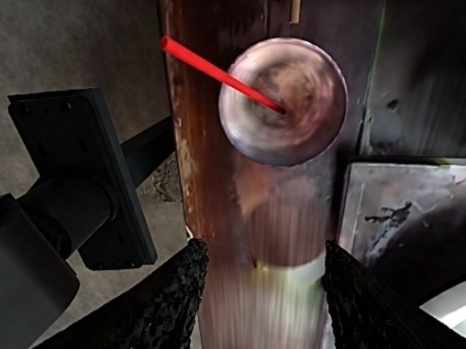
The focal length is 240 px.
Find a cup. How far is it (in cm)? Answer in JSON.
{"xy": [283, 120], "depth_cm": 23.9}
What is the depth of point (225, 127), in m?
0.176
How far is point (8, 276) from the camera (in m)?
0.134
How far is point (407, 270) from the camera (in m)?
0.300
